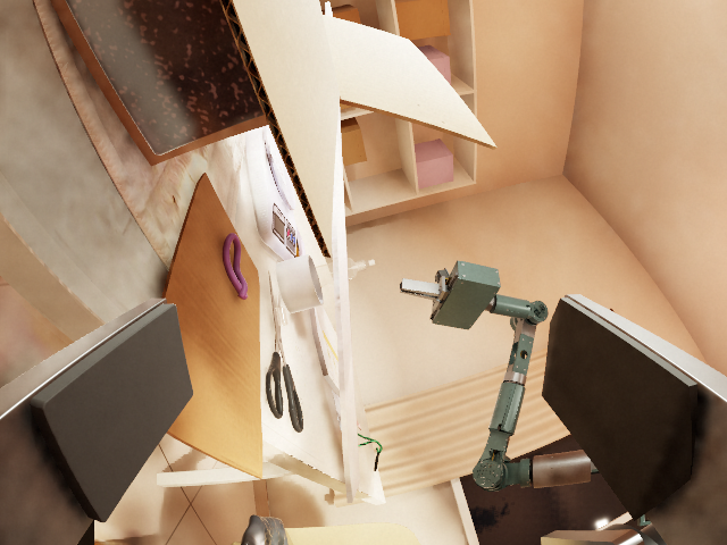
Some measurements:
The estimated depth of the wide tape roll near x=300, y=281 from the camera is 48.9 cm.
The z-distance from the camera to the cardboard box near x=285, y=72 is 8.9 cm.
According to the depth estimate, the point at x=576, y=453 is 53.6 cm from the camera.
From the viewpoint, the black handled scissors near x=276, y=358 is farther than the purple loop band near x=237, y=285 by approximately 7.7 cm.
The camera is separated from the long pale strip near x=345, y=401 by 51.6 cm.
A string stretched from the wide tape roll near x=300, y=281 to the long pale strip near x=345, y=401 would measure 19.3 cm.
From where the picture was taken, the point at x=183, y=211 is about 23.4 cm away.
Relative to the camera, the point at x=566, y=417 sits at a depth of 6.2 cm.
